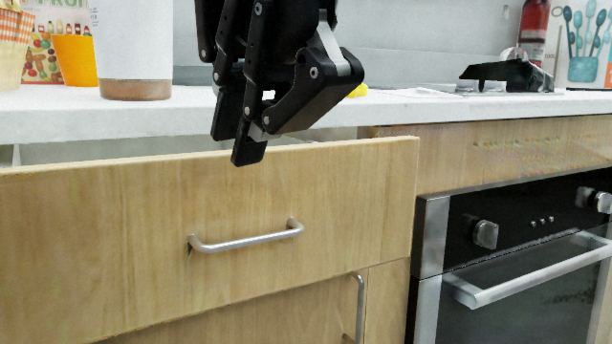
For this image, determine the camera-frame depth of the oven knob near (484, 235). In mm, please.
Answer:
695 millimetres
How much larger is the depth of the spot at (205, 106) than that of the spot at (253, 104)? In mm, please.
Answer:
197 millimetres
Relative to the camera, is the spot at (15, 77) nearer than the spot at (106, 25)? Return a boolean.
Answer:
false
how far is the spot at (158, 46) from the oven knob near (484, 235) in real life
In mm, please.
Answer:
543 millimetres
